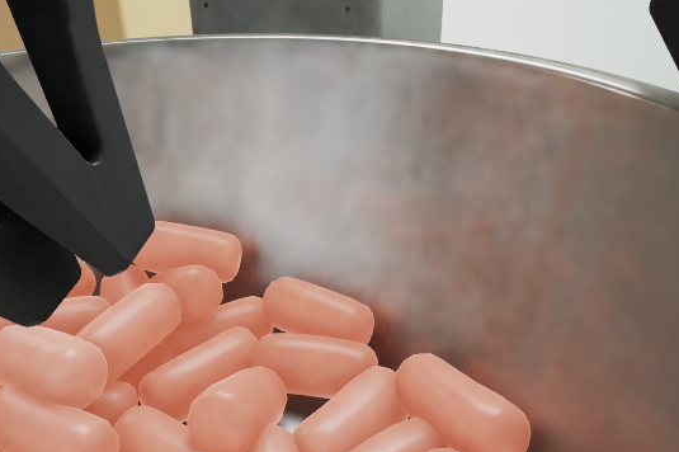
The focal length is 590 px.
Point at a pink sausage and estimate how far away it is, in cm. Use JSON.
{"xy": [501, 428], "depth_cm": 13.9}
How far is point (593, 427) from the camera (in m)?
0.127
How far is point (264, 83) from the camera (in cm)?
21.8
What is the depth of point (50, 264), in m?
0.093
